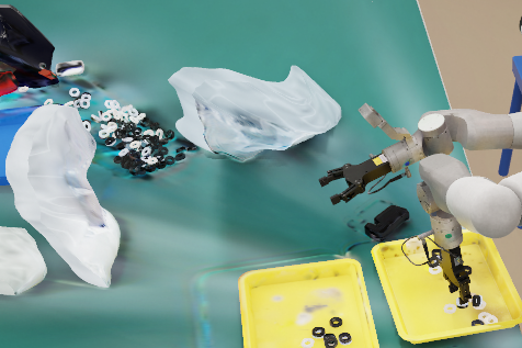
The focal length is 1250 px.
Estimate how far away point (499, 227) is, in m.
2.021
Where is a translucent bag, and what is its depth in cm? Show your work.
Position in the image: (222, 113)
Opposite edges: (184, 114), (340, 112)
Size in pixels = sqrt((340 - 184)^2 + (114 - 112)^2) = 156 px
Actual size: about 39.6 cm
Depth = focal length * actual size / size in pixels = 1250 * 39.6 / 156 = 317.3 cm
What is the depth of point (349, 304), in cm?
257.7
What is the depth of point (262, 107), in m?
3.032
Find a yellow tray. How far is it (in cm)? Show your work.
Position in the image: (282, 301)
Opposite edges: (242, 326), (370, 309)
Size in pixels = sqrt((370 - 242)^2 + (326 - 309)^2) = 129 px
Actual size: about 26.0 cm
Depth = focal length * actual size / size in pixels = 1250 * 26.0 / 129 = 251.9 cm
